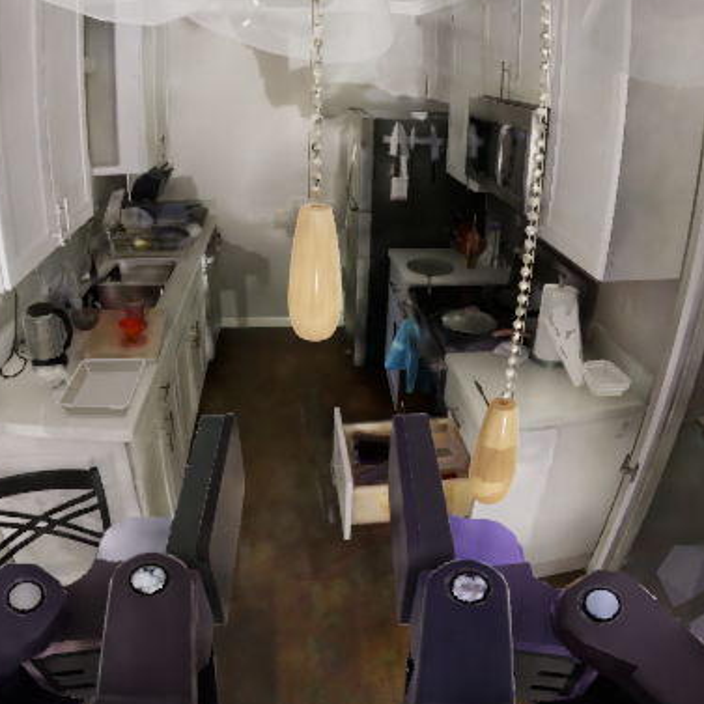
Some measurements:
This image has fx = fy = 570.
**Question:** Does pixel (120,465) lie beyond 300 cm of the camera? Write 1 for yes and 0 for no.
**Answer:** 0

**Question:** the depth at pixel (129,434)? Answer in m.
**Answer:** 1.671 m, roughly.

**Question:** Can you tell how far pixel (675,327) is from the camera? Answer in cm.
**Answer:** Around 168.5 cm.

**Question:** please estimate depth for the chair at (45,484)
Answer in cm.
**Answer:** 150.6 cm from the camera.

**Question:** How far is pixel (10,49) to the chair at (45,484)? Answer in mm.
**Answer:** It's about 1278 mm.

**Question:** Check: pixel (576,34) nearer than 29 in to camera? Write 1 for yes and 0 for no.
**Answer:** 0

